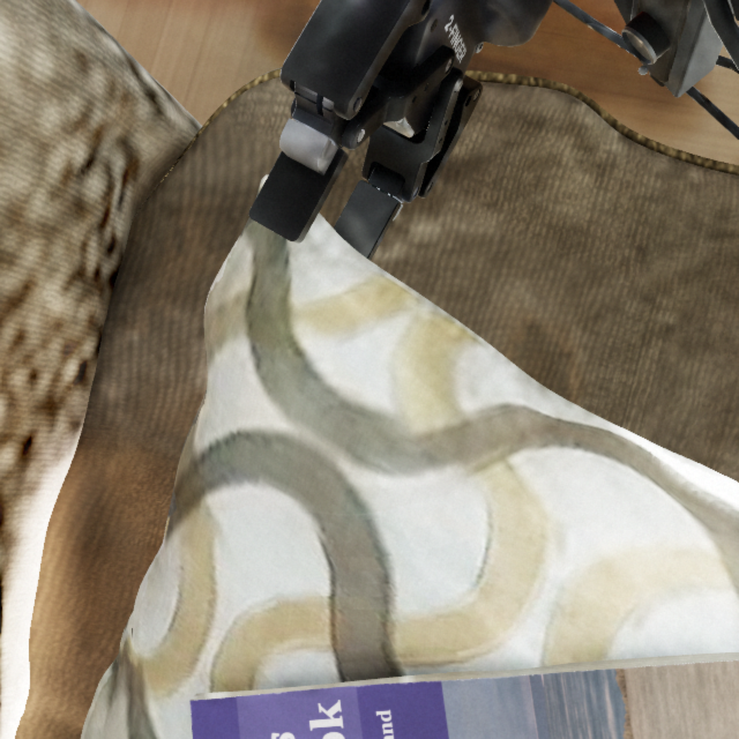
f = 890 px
From the viewpoint of this photo, pixel (680, 280) is 49 centimetres away.
The actual distance between pixel (284, 76) and pixel (640, 707) is close to 23 centimetres.
The camera is separated from pixel (284, 76) by 30 centimetres.
The depth of pixel (364, 54) is 29 centimetres.
The direct distance between pixel (642, 119) and pixel (364, 54) works out to 79 centimetres.
Between pixel (640, 707) and pixel (642, 119), the more distant from the lens is pixel (642, 119).
The depth of pixel (538, 531) is 29 centimetres.
